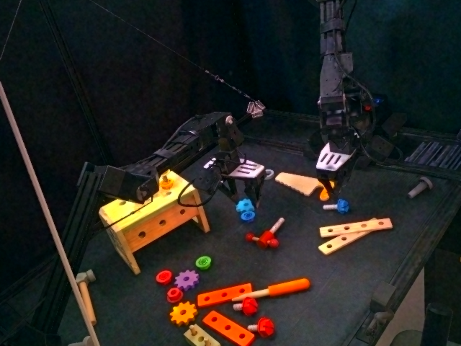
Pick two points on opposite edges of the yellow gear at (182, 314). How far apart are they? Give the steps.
Actual size ≈ 5.4 cm
Edge pixels: (171, 322), (195, 306)
Size in the image = √((195 - 171)² + (322 - 306)²) = 29 px
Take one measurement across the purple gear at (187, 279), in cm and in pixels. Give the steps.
Actual size ≈ 5.2 cm
Edge pixels: (175, 284), (198, 276)
Size in the image = √((198 - 175)² + (284 - 276)²) = 24 px
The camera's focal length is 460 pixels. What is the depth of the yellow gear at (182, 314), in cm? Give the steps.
Distance = focal length · actual size / size in the image = 460 · 5.4 / 29 = 85.7 cm
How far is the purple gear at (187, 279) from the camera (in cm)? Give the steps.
Distance = focal length · actual size / size in the image = 460 · 5.2 / 24 = 99.7 cm
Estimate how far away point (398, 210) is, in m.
1.02
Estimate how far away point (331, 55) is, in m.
0.93
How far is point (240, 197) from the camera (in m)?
1.21
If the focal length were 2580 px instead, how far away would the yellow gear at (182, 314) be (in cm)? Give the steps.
Distance = focal length · actual size / size in the image = 2580 · 5.4 / 29 = 480.4 cm
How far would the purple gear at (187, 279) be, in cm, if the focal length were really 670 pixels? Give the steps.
Distance = focal length · actual size / size in the image = 670 · 5.2 / 24 = 145.2 cm
